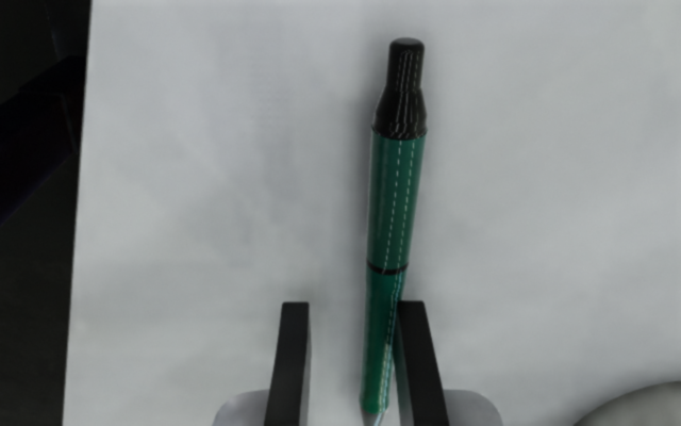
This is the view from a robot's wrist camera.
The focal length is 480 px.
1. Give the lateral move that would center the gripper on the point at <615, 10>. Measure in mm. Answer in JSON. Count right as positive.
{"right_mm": 53}
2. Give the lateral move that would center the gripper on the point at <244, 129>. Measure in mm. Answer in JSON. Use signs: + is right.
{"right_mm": -26}
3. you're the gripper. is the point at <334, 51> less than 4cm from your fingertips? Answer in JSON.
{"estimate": false}
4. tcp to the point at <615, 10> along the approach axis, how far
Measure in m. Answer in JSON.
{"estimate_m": 0.012}
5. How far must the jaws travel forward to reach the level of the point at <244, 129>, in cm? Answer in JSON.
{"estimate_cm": 1.3}
